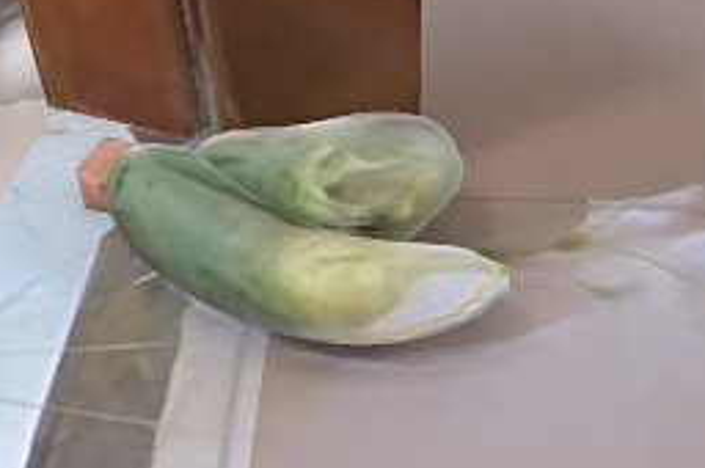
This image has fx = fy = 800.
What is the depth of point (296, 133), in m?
0.582
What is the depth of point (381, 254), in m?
0.491
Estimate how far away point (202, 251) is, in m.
0.516
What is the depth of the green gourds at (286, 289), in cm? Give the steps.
True span ≈ 7.4 cm
Edges: (272, 331), (310, 223)
Span in pixels = √((310 − 272)² + (331 − 223)²) = 114 px
Distance from the camera = focal length × true span ÷ span in pixels = 800 × 7.4 ÷ 114 = 51.9 cm
